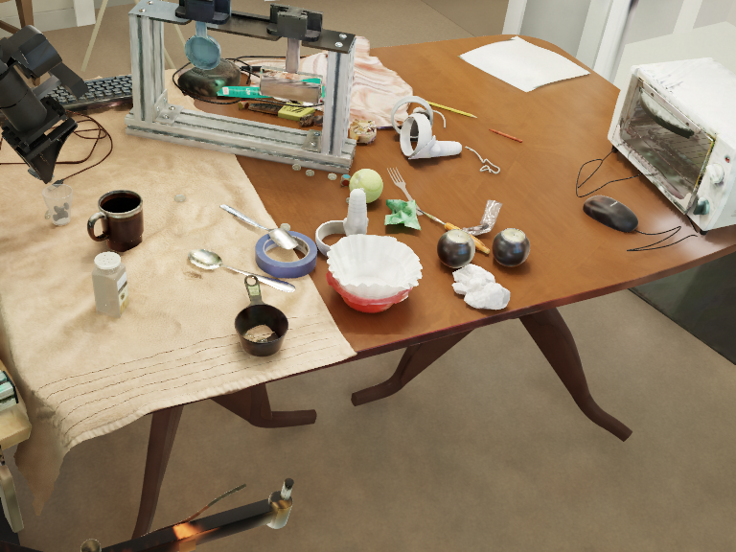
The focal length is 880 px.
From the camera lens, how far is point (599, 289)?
1585 millimetres

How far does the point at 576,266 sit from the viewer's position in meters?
1.628

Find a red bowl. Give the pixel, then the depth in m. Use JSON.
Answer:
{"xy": [362, 307], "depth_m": 1.449}

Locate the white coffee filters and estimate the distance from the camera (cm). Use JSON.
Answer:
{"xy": [381, 260], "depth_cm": 151.8}

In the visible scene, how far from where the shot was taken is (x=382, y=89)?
2.037m

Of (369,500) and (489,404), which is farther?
(489,404)

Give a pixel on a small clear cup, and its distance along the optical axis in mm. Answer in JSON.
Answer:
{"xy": [58, 200], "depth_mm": 1520}

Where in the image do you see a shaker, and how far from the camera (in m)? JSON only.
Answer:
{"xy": [112, 287], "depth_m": 1.349}

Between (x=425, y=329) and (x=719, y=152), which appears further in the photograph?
(x=719, y=152)

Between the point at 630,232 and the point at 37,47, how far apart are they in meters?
1.121

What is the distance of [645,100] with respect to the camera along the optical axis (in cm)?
177.7

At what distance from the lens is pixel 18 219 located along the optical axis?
156.5cm

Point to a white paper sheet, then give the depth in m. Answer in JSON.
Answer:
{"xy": [531, 71], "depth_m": 2.243}

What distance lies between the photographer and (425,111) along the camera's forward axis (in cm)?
192.0

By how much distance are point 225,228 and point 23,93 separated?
1.345 feet

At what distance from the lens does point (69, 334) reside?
135.5cm

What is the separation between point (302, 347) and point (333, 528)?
0.803 metres

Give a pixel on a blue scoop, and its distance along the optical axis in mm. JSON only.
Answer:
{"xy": [200, 53], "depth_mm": 1747}

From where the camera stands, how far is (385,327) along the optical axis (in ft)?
4.747

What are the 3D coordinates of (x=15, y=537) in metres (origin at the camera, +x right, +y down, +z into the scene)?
(-0.713, 0.528, 1.787)

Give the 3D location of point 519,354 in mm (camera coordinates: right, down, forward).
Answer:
(438, 225, 2543)

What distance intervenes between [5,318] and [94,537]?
0.777m

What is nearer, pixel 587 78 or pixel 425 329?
pixel 425 329
